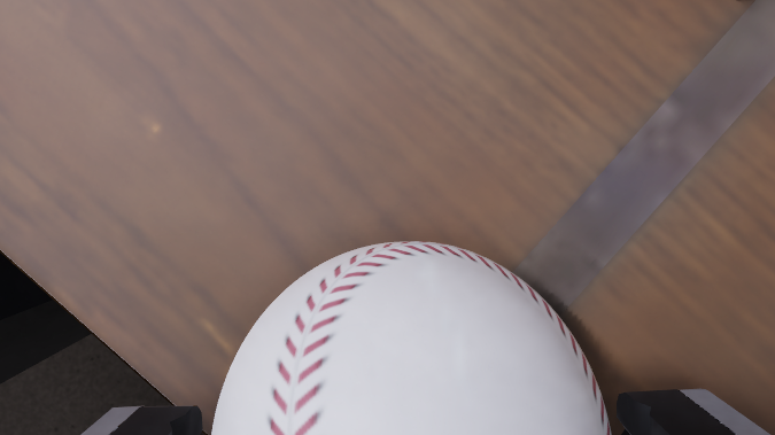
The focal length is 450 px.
> how far forward must the claw go to be level with pixel (76, 32)
Give it in inches. Digits only.
1.6
> How far forward is pixel (138, 296), measured from the fingertips along where the gripper points? Give it in inches. Digits only.
1.6
> How far are the pincers' tips from pixel (209, 327)? Give it in inches. Digits only.
2.6
